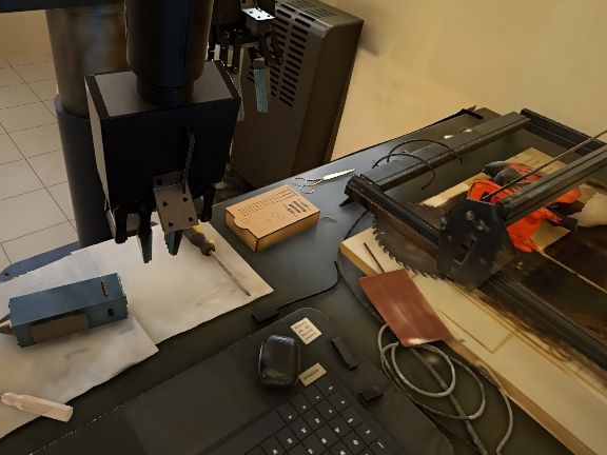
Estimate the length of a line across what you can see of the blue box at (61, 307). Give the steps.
Physical size ≈ 5.9 cm
Endpoints: (56, 287), (68, 335)
Size in pixels = sqrt((68 - 56)^2 + (335 - 287)^2) = 49 px
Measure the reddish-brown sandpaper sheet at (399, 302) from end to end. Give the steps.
Physical size ≈ 11.5 cm
Endpoints: (379, 274), (428, 342)
Size in pixels = sqrt((428 - 379)^2 + (342 - 274)^2) = 84 px
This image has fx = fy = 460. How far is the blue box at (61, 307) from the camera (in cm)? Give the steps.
Depth = focal length * physical size / size in pixels = 460 * 5.9 / 49 = 55.4 cm
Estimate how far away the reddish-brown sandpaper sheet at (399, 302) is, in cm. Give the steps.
Depth = focal length * physical size / size in pixels = 460 * 11.5 / 84 = 63.0 cm
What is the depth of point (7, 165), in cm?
205.7
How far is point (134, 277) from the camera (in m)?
0.638
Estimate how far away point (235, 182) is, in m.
1.968
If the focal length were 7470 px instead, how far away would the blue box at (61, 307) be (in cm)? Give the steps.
Depth = focal length * physical size / size in pixels = 7470 * 5.9 / 49 = 899.4 cm
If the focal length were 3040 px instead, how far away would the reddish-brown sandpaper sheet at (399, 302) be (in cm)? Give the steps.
Depth = focal length * physical size / size in pixels = 3040 * 11.5 / 84 = 416.2 cm
